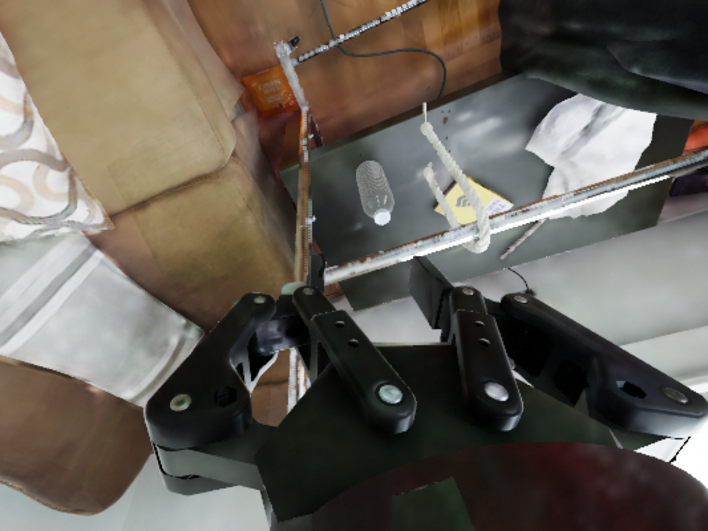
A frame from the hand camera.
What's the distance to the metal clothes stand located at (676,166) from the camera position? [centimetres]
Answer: 34.8 centimetres.
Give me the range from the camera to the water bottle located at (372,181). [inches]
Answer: 25.9 inches.
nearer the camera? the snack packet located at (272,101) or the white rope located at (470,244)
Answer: The white rope.
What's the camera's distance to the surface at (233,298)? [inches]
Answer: 38.6 inches.
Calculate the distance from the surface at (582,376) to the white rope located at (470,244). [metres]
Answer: 0.302 metres.
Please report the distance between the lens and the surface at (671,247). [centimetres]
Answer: 131.7 centimetres.
